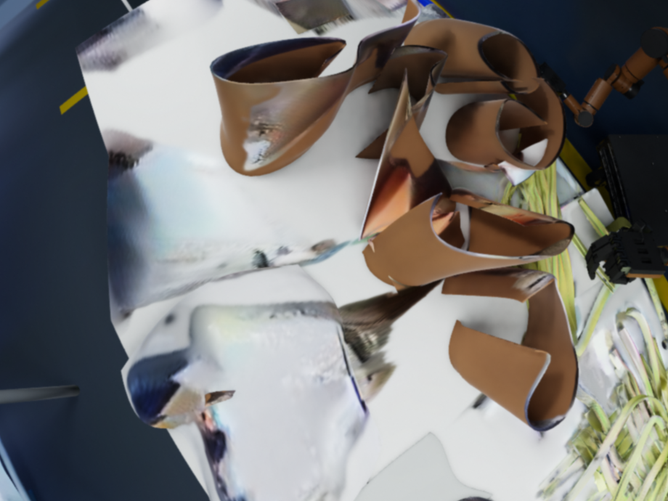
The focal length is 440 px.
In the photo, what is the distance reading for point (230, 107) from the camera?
3.471 feet

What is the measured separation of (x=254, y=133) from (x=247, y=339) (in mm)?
524

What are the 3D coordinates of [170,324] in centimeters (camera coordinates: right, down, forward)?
(-43.2, 19.1, 109.0)

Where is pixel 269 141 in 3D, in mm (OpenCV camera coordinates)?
(-171, -285, 1120)

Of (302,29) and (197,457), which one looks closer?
(197,457)

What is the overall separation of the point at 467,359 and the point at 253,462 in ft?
1.959

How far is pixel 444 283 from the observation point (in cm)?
114.3

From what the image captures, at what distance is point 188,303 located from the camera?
1.103 metres

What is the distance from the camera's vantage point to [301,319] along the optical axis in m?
1.082

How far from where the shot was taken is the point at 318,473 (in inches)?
39.64

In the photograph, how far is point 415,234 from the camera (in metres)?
0.913

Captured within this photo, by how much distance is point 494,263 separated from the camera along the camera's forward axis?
0.882m

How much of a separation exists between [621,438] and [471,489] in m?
0.472

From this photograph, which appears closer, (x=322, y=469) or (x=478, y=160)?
(x=322, y=469)

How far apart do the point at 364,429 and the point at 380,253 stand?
454mm

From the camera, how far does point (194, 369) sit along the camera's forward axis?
3.462ft

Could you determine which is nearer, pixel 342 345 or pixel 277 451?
pixel 277 451
